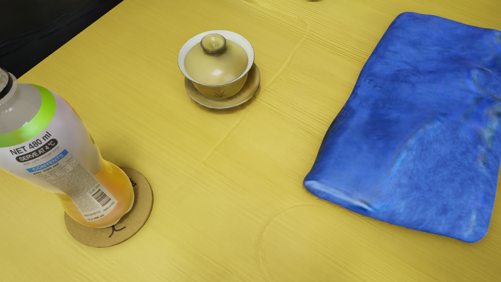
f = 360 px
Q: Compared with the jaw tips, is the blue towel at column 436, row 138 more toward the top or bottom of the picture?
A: top
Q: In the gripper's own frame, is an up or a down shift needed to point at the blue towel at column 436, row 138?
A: down
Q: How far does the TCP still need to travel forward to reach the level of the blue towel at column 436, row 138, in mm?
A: 273 mm
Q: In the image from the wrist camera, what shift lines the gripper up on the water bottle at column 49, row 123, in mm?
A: left by 150 mm; up by 3 mm
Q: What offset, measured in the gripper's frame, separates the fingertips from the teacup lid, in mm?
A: left by 73 mm; up by 22 mm; forward by 331 mm
